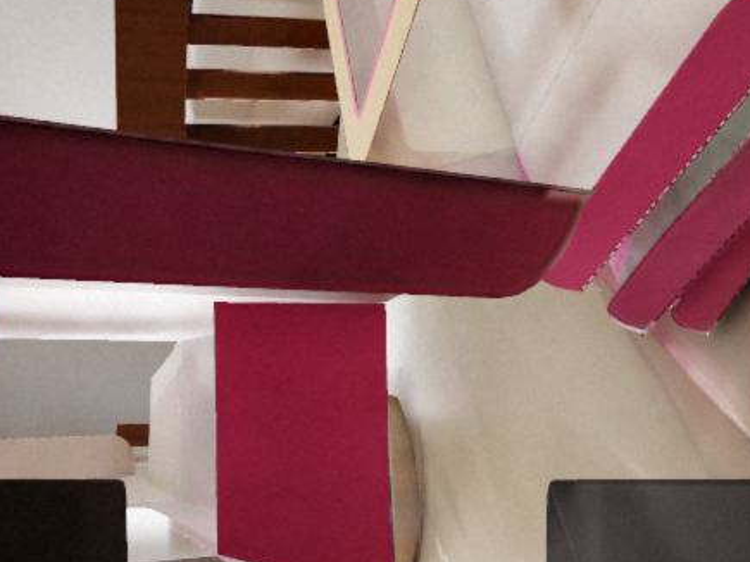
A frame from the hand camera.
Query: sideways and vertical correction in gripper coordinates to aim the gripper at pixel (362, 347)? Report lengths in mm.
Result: 5 mm to the right, then 13 mm up
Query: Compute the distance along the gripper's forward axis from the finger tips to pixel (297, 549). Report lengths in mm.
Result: 27 mm
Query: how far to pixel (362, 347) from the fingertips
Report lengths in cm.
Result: 4.4 cm
